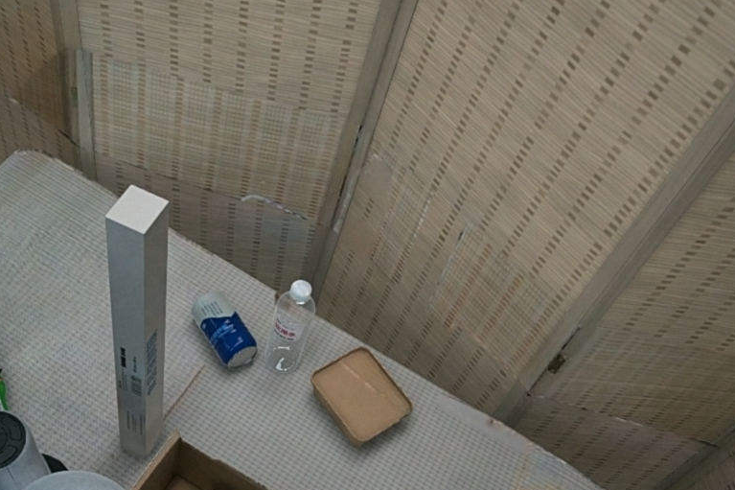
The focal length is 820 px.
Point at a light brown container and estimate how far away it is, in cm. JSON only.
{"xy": [364, 401], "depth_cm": 131.0}
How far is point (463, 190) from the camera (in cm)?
137.6
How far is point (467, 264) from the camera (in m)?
1.452
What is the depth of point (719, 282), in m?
1.201
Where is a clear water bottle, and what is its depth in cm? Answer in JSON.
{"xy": [296, 332], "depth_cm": 125.7}
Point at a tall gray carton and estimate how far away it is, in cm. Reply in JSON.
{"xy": [138, 302], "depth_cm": 90.8}
